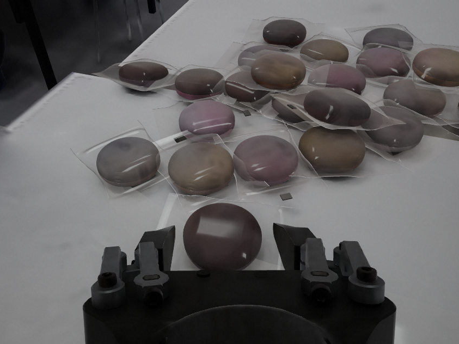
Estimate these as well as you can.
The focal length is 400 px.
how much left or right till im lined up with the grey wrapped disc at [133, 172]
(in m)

Looks like 0.060 metres left.

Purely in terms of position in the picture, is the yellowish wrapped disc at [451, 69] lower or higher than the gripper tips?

In the picture, the yellowish wrapped disc at [451, 69] appears higher than the gripper tips.

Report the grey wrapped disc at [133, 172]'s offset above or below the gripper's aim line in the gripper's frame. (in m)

The gripper should go 0.028 metres up.

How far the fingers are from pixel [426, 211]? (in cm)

approx 13.1 centimetres

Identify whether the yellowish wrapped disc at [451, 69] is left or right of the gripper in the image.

Looks like right.

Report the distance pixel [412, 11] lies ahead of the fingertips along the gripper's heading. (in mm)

Approximately 269 millimetres.

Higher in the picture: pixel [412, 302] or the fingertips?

The fingertips are higher in the picture.

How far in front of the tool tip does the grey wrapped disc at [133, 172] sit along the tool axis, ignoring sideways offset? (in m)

Roughly 0.035 metres ahead of the tips.

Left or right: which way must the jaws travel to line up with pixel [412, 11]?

From what I can see, right.

